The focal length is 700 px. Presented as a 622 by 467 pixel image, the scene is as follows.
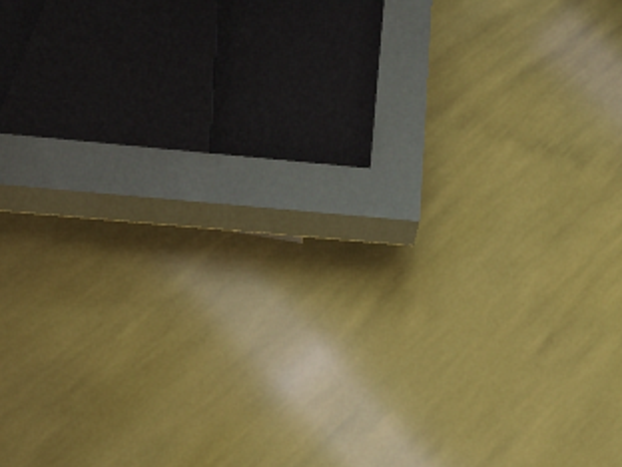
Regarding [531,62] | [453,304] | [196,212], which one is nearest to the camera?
[196,212]

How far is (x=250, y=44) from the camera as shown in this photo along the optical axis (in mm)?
178

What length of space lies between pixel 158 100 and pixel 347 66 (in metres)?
0.045

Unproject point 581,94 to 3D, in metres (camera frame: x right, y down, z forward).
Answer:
(0.085, -0.044, 0.211)

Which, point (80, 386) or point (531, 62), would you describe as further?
point (531, 62)

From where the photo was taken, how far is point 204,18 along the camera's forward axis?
0.587 ft

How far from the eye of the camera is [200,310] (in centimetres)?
19.1

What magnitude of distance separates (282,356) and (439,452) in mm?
48

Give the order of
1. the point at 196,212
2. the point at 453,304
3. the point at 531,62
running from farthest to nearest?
the point at 531,62 → the point at 453,304 → the point at 196,212

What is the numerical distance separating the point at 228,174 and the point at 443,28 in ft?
0.327

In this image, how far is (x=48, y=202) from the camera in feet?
0.557

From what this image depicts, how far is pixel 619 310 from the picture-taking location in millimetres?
184

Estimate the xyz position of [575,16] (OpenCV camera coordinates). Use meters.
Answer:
(0.087, -0.071, 0.222)

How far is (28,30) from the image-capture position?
0.182 meters

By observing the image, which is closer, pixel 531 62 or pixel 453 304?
pixel 453 304

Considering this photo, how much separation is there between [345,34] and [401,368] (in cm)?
8.6

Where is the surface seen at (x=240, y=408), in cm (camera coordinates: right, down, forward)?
(-1.7, 4.4, 18.0)

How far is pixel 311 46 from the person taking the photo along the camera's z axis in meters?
0.178

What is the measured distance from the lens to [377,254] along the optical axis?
19.4cm

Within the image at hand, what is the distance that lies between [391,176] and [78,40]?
80mm

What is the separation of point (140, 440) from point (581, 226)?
0.132m

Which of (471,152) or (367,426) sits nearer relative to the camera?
(367,426)

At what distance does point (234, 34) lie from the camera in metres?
0.180
